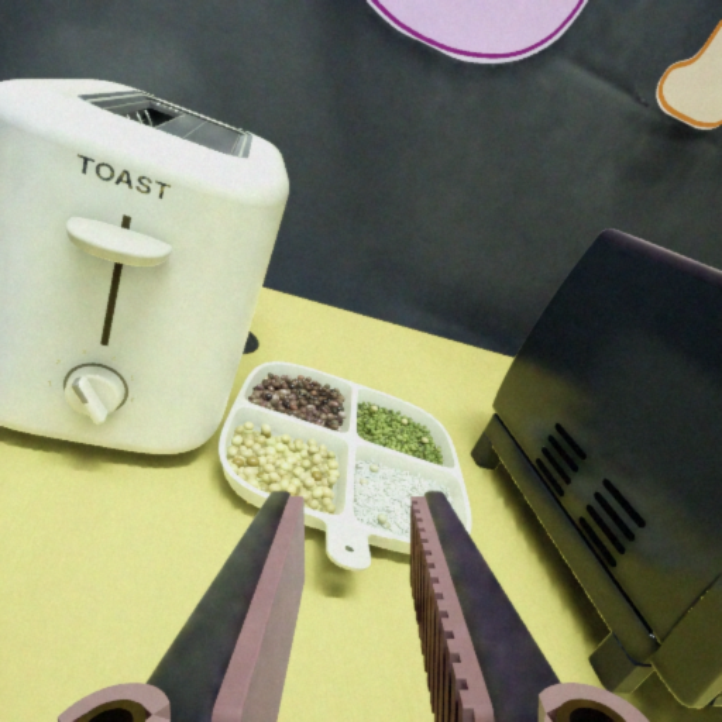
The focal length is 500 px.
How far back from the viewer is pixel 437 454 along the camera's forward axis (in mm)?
385

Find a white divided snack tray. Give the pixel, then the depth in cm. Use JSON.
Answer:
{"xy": [356, 537], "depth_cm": 25.7}

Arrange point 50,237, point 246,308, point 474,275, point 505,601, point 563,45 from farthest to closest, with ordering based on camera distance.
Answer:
point 474,275 → point 563,45 → point 246,308 → point 50,237 → point 505,601

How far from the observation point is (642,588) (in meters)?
0.255

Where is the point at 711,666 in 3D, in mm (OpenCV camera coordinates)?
(154, 134, 220)

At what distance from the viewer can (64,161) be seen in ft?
0.649

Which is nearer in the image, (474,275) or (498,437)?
(498,437)

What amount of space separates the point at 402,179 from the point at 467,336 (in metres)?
0.240

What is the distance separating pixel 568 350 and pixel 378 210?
0.364m

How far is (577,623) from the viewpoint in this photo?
29.5 cm

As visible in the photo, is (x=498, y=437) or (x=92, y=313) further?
(x=498, y=437)

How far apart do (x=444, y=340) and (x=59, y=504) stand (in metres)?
0.500

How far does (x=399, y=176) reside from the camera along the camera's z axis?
61.8 cm

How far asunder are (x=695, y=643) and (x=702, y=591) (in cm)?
2.3

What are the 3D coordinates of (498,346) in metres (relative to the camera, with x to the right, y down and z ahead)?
(0.205, -0.022, 0.748)

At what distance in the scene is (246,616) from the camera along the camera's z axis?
6.6 cm

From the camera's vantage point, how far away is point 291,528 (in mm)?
91

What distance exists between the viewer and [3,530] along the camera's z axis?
216 mm
